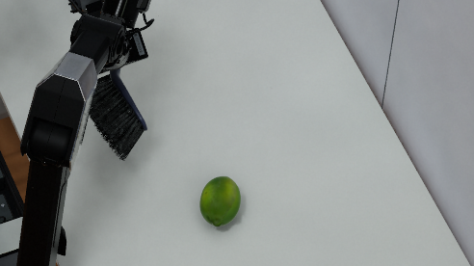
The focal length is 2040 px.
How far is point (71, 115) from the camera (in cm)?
290.3
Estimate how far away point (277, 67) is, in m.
3.427
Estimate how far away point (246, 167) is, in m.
3.310
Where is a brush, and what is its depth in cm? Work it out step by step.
Pixel: (118, 120)
Edge pixels: (95, 126), (136, 106)
Size in the image = √((136 − 95)² + (126 − 106)²) = 46 px
Physical size ≈ 7.1 cm
Depth = focal length × physical size / size in the image = 2040 × 7.1 / 46 = 314.9 cm
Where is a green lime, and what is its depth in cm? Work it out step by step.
Pixel: (226, 196)
Edge pixels: (220, 176), (220, 226)
Size in the image = 226 − 176 = 50 px
Physical size ≈ 8.0 cm
Depth = focal length × physical size / size in the image = 2040 × 8.0 / 50 = 326.4 cm
